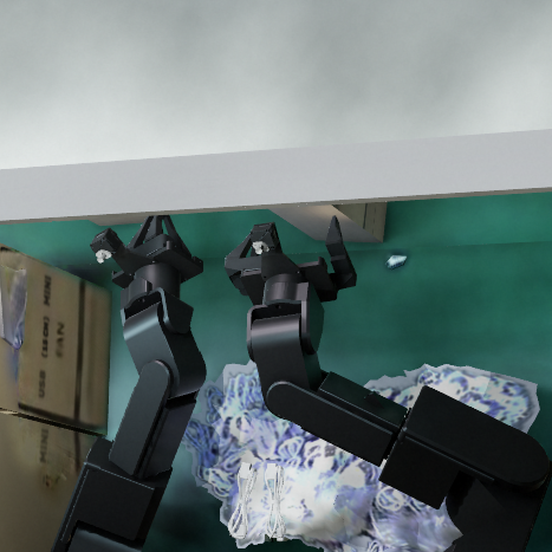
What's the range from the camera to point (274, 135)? about 1.70 m
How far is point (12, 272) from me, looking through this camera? about 2.10 m
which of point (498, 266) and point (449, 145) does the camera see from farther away point (498, 266)
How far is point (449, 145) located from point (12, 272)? about 0.83 m
